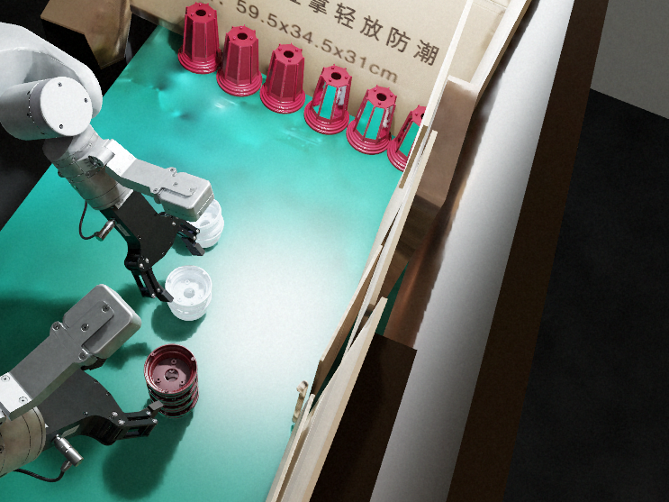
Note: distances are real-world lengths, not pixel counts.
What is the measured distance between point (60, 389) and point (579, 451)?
146.1 centimetres

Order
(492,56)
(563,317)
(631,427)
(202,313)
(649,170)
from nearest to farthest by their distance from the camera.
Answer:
(492,56)
(202,313)
(631,427)
(563,317)
(649,170)

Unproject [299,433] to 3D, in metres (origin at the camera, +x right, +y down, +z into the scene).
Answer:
(-0.036, 0.186, 0.690)

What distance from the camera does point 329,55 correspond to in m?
1.06

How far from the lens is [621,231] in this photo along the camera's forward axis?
6.820ft

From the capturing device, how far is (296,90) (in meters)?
1.10

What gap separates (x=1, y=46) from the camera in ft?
2.28

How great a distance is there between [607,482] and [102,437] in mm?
1451

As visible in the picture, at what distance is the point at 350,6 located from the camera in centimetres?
96.8

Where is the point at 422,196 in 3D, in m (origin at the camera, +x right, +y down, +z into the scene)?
(0.094, -0.059, 0.721)

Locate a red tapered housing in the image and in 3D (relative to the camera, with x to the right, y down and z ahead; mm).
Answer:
(201, 23), at (-210, -357, 1060)

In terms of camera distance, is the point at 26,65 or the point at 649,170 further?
the point at 649,170

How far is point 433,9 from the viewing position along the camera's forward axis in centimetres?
91.3

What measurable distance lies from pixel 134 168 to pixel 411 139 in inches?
19.21

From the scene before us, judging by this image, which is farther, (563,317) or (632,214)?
(632,214)

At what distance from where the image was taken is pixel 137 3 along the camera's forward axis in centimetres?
115.2

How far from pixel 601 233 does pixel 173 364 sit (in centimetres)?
163.4

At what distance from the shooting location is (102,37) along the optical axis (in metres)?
1.18
